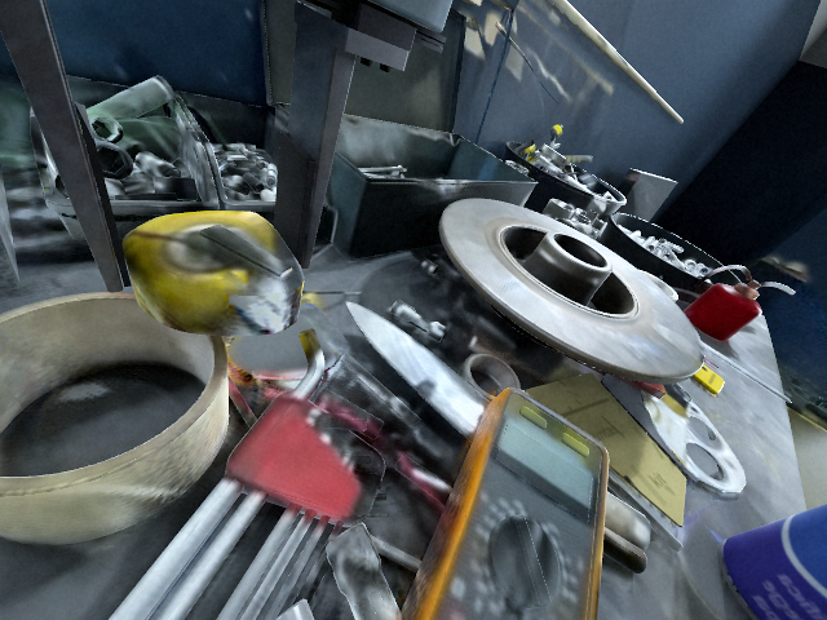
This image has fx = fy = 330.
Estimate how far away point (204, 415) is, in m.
0.130
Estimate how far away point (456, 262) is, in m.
0.259
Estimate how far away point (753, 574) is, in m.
0.192
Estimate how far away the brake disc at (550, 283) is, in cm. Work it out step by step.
Physical size ~ 24.0 cm
Endpoints: (439, 222), (702, 366)
Apparent size = sqrt((702 - 439)**2 + (366 - 222)**2) = 300 px
Depth = focal length * physical size / apparent size = 330 * 24.0 / 300 = 26.4 cm
